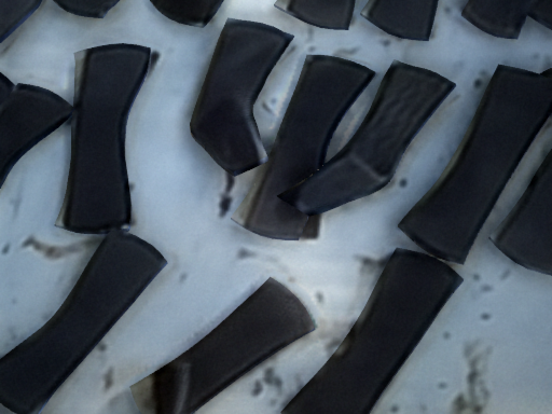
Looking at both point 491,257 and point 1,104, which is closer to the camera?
point 491,257

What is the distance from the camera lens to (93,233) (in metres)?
0.414

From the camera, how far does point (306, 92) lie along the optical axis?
0.423m

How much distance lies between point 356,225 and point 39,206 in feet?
0.304

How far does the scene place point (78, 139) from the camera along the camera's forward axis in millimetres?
427

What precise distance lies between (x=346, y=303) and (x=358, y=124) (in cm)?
5.5

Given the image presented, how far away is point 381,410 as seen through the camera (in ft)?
1.256

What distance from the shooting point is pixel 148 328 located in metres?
0.402

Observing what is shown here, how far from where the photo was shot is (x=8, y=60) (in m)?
0.444

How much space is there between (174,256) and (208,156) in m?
0.032

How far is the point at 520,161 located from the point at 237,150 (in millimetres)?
79

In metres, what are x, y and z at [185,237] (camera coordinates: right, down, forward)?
(-0.025, 0.009, 0.412)

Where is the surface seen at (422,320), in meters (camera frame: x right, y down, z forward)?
(0.039, 0.030, 0.390)

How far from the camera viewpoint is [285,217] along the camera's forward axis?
0.408 meters

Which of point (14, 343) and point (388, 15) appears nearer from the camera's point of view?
point (14, 343)

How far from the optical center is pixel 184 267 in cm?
40.8
